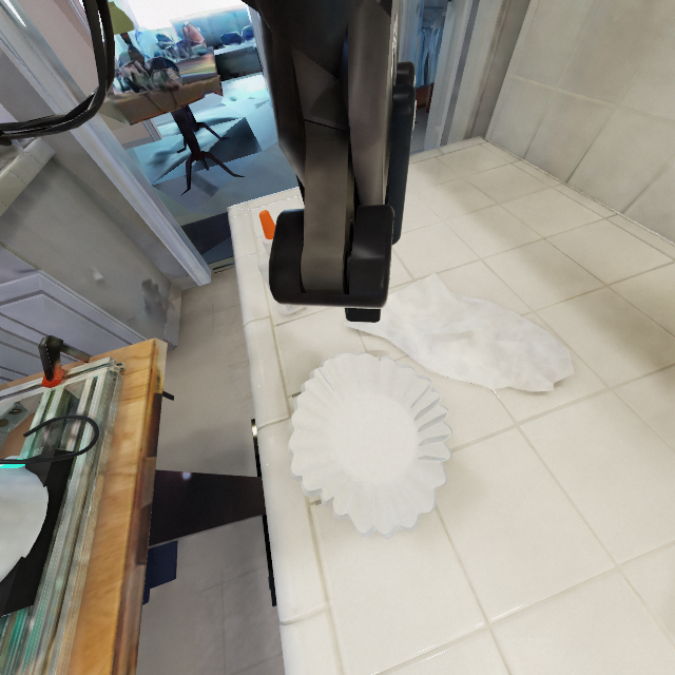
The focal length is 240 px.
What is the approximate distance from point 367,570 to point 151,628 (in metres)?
1.271

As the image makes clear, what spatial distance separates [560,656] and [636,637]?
5.5 centimetres

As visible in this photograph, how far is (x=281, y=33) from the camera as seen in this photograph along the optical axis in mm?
39

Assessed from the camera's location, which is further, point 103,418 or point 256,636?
point 256,636

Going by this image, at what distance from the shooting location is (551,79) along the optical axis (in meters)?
0.415

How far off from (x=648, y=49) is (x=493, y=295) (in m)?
0.368

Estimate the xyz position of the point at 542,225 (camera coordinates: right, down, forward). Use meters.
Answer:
(0.337, -0.184, 0.393)

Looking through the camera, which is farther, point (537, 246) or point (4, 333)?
point (4, 333)

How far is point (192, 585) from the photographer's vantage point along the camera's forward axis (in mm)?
902

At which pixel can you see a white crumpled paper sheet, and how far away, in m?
[526,348], 0.277 m

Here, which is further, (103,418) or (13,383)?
(13,383)

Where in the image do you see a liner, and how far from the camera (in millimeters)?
(345,449), 243 millimeters

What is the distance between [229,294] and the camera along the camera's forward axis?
5.578 ft

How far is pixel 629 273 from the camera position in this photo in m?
0.325

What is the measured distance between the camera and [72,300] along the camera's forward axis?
3.182 ft

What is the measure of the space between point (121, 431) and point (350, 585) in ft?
1.444

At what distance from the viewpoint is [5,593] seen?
26.4 centimetres

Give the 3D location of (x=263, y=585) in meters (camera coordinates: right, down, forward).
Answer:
(-0.273, 0.913, 0.879)

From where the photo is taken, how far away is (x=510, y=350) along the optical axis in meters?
0.279
